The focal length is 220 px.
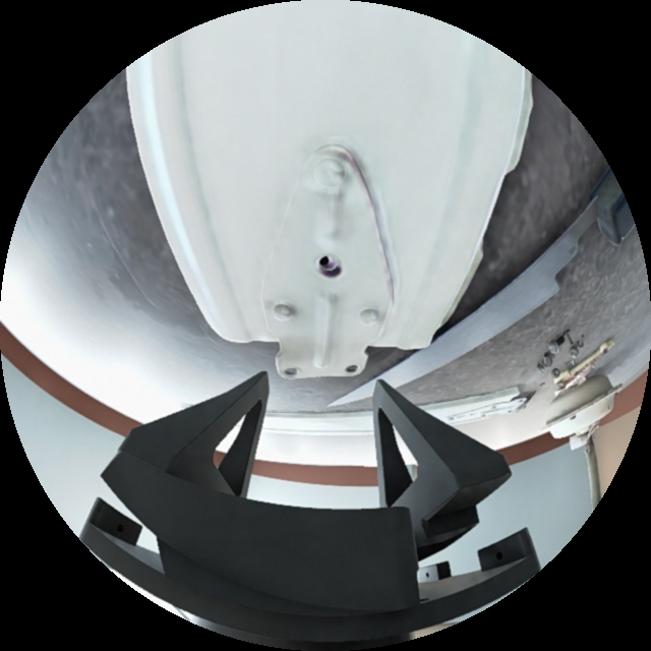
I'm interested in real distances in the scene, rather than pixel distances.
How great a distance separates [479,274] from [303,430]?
0.287 meters

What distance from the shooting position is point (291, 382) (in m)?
0.165

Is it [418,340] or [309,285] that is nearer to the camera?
[309,285]

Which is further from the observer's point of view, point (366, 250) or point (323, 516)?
point (366, 250)

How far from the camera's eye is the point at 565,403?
0.632 feet

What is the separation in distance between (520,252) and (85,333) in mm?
341

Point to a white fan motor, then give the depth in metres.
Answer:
[557, 416], 0.200 metres

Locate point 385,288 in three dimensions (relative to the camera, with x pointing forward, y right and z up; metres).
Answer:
(0.075, 0.021, 0.013)

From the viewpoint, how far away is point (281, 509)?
31 millimetres

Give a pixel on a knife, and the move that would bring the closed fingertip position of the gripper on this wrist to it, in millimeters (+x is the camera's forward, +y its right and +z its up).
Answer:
[448,346], offset (-6, 67, 20)

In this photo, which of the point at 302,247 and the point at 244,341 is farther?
the point at 244,341

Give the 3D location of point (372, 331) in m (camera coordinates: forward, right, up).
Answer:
(0.095, 0.020, -0.002)

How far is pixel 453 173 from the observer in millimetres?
43

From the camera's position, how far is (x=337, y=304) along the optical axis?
8.3cm

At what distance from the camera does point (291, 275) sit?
0.073 metres

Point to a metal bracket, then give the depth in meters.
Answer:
(564, 380), 0.164 meters

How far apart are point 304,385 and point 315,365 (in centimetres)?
5.6

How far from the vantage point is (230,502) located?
0.030 meters

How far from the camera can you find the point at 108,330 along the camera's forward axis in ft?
0.420

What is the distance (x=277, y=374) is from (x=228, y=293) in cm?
8.8
